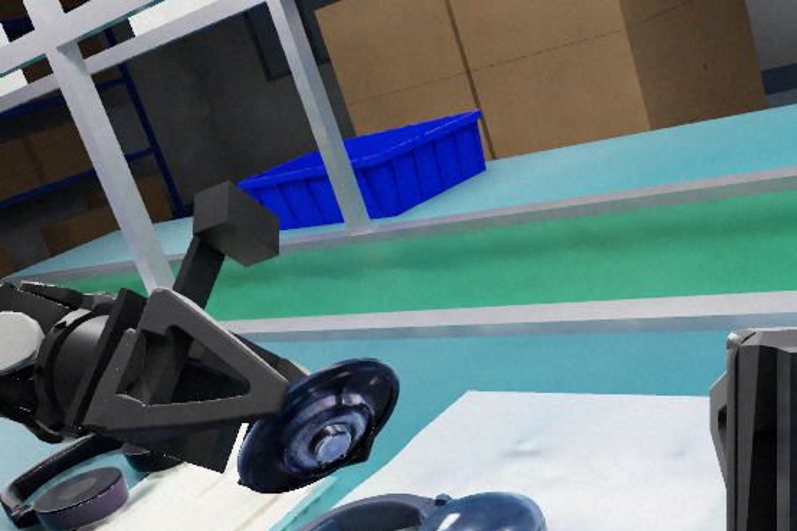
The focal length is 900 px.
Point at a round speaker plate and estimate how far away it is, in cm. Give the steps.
Location: (356, 412)
Edge pixels: (254, 490), (383, 361)
Apparent size = √((383 − 254)² + (490 − 361)²) = 182 px
Actual size ≈ 8.0 cm
Depth = focal length × actual size ÷ apparent size = 900 × 8.0 ÷ 182 = 39.6 cm
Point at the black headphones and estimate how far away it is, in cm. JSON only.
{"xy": [81, 491], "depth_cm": 76.9}
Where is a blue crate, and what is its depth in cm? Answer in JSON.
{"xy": [393, 183], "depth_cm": 165.6}
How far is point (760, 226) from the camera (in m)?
0.977
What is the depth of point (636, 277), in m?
0.945
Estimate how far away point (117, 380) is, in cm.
38.3
